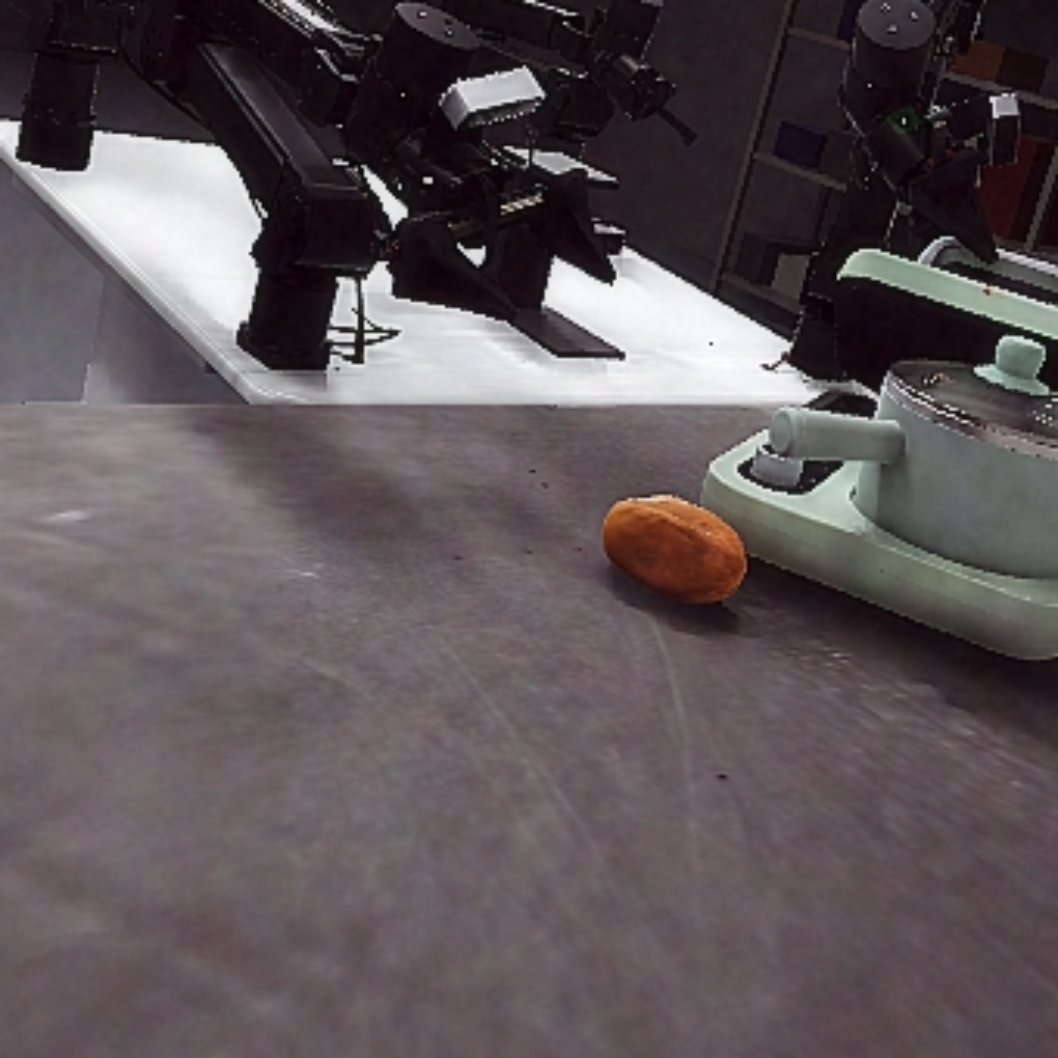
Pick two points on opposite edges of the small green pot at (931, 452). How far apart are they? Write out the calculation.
Real span ≈ 8.6 cm
Opposite edges: (913, 544), (952, 417)
Span in the image = √((952 − 913)² + (544 − 417)²) = 133 px
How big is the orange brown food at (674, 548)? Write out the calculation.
Real span ≈ 9.2 cm
Opposite edges: (607, 515), (740, 581)
Span in the image = √((740 − 607)² + (581 − 515)²) = 148 px
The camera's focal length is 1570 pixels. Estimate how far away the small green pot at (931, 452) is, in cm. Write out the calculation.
Depth = focal length × real span ÷ span in the image = 1570 × 8.6 ÷ 133 = 101.5 cm
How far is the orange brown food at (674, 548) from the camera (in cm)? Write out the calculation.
Depth = focal length × real span ÷ span in the image = 1570 × 9.2 ÷ 148 = 97.6 cm
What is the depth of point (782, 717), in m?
0.84
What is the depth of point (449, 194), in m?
1.02
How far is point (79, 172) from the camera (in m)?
1.53
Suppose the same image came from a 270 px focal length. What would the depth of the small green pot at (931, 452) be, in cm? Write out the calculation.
Depth = focal length × real span ÷ span in the image = 270 × 8.6 ÷ 133 = 17.5 cm
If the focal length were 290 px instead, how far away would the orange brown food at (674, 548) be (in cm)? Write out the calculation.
Depth = focal length × real span ÷ span in the image = 290 × 9.2 ÷ 148 = 18.0 cm
